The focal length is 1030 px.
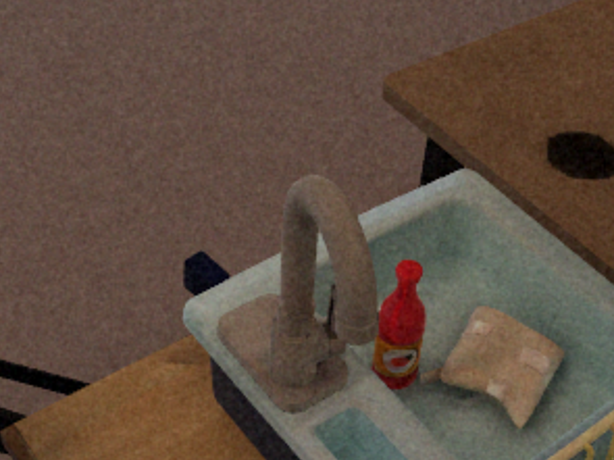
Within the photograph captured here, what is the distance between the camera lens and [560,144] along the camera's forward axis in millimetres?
1008

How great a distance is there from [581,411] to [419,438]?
155 millimetres

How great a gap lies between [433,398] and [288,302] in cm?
17.7

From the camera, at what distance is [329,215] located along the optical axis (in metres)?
0.489

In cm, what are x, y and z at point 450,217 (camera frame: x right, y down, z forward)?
(11.0, -1.0, 78.1)

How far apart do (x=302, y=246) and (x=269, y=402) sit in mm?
127

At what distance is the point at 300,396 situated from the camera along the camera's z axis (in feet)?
2.055

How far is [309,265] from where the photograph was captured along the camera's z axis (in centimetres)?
56.6

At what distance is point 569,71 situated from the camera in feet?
3.614

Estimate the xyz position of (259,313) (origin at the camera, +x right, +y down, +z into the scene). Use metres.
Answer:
(-0.030, 0.054, 0.673)

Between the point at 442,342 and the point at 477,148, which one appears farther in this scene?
the point at 477,148

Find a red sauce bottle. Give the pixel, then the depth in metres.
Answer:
[402,334], 0.672 metres

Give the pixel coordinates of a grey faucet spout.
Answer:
(292,342)

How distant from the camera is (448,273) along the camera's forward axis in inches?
31.46

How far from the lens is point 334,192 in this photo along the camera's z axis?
19.59 inches

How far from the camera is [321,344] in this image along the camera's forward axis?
0.617 metres

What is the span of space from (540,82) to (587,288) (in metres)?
0.424
